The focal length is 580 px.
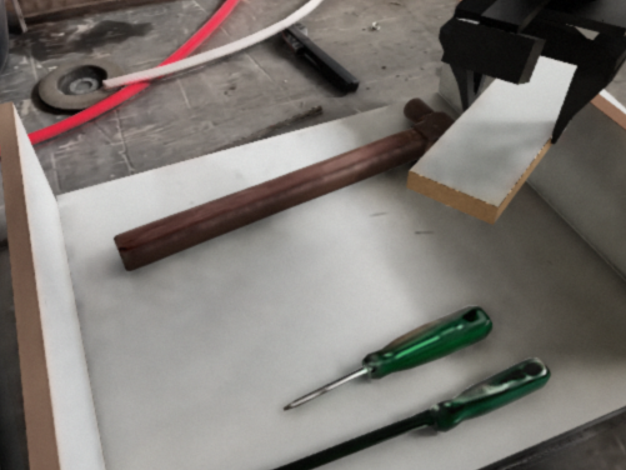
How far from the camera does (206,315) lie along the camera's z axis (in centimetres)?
49.6

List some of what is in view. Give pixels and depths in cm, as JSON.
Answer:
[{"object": "long green screwdriver", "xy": [535, 370], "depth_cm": 43.8}]

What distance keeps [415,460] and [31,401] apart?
0.262 m

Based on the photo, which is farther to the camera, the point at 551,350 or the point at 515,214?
the point at 515,214

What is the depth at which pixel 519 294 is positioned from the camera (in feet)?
1.685

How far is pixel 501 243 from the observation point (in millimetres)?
553

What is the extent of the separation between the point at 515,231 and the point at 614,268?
89 millimetres

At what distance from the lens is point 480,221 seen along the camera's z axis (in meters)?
0.572

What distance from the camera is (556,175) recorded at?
567 mm

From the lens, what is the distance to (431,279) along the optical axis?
1.719ft

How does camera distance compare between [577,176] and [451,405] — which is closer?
[451,405]

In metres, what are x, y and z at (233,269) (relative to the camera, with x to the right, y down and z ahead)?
(-0.074, 0.032, 0.530)

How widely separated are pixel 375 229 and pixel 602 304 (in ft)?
0.676

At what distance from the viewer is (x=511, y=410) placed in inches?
17.37

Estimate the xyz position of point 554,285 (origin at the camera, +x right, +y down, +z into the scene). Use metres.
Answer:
(0.212, 0.045, 0.520)

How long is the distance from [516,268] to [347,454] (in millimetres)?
238

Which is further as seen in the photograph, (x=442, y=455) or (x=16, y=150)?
(x=16, y=150)

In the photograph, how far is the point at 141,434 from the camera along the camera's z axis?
42.4 cm
